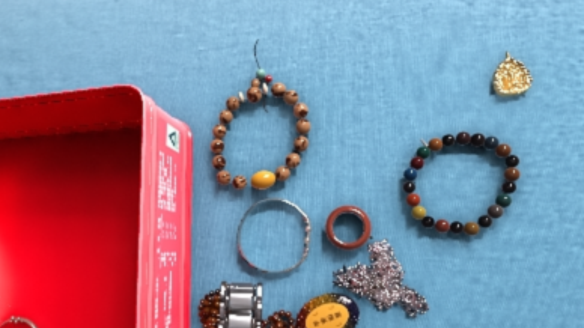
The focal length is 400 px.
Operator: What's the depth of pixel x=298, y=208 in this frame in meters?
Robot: about 0.266 meters
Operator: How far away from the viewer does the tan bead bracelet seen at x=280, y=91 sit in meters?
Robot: about 0.282 meters
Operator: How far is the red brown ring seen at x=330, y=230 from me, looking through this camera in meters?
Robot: about 0.256 meters
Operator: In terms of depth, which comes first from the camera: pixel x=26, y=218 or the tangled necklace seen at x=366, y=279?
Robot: the tangled necklace seen at x=366, y=279
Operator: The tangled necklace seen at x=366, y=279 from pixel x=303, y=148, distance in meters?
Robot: about 0.094 meters
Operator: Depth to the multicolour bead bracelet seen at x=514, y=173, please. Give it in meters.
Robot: about 0.250 meters
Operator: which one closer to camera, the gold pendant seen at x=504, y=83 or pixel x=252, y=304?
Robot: pixel x=252, y=304
